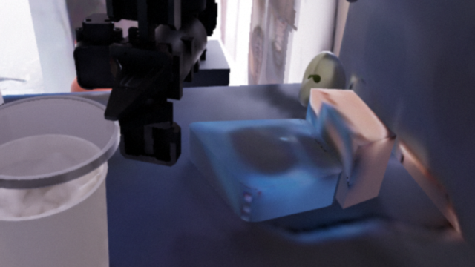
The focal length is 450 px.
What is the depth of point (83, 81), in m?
0.45
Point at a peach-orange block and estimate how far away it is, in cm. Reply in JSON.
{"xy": [363, 177], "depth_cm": 54.1}
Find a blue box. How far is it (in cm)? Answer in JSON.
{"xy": [284, 181], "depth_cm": 51.3}
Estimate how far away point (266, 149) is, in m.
0.56
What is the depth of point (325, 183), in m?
0.53
